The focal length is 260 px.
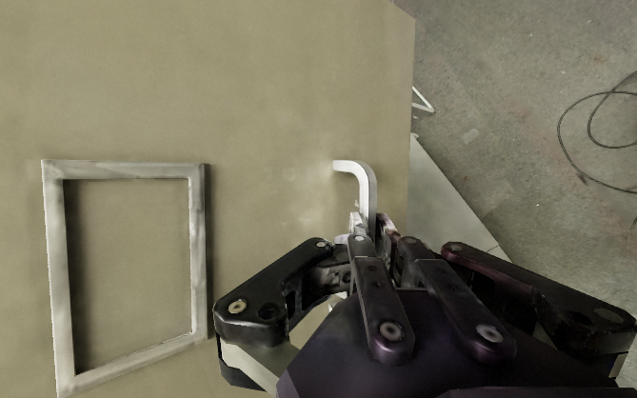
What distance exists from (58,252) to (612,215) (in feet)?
4.135

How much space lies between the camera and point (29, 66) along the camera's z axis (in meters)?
0.081

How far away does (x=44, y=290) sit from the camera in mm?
91

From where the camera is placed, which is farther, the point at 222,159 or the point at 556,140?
the point at 556,140

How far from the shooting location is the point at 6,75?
0.078 metres

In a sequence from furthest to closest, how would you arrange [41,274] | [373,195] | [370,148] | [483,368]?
[370,148], [373,195], [41,274], [483,368]

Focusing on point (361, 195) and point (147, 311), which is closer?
point (147, 311)

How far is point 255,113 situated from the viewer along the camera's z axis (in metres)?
0.135

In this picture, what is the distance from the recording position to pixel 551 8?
891 millimetres

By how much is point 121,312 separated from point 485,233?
1.111m

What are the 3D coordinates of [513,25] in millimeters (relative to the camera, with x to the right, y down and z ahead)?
(745, -667, 973)

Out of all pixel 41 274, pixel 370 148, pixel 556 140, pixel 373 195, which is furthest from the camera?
pixel 556 140

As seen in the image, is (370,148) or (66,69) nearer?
(66,69)

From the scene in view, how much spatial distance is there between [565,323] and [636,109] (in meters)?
1.158

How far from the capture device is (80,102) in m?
0.090

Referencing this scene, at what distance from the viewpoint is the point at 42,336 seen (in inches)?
3.63

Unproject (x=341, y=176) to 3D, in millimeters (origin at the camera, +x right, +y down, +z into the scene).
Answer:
(16, -16, 182)

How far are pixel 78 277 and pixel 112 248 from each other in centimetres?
1.4

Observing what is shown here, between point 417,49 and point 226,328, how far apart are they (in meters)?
1.513

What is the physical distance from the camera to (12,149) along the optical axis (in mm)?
81

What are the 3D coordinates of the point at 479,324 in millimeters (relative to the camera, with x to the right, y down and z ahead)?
(44, 34, 73)

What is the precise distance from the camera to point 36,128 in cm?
8.4
